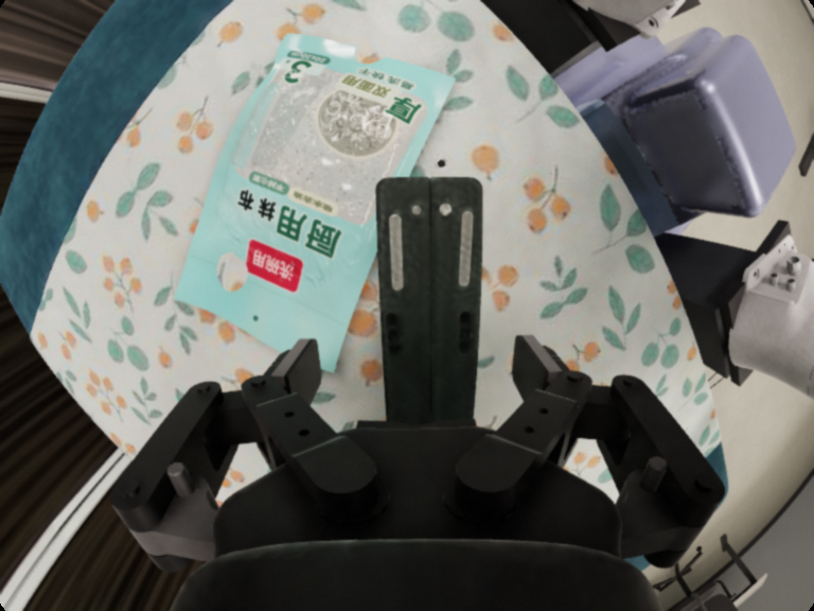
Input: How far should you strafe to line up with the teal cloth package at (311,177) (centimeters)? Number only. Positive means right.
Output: -8.3
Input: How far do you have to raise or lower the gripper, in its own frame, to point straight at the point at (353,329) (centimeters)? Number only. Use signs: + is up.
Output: -4.8
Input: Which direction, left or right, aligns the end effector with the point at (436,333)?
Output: right
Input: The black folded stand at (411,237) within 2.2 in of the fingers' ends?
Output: No.
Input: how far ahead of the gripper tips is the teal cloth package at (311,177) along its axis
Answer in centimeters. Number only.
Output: 13.1
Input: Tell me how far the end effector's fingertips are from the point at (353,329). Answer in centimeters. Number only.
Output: 17.0
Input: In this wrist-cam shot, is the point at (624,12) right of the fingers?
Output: Yes.
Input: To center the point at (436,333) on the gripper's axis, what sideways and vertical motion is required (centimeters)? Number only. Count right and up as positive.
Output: 1.2, -1.4
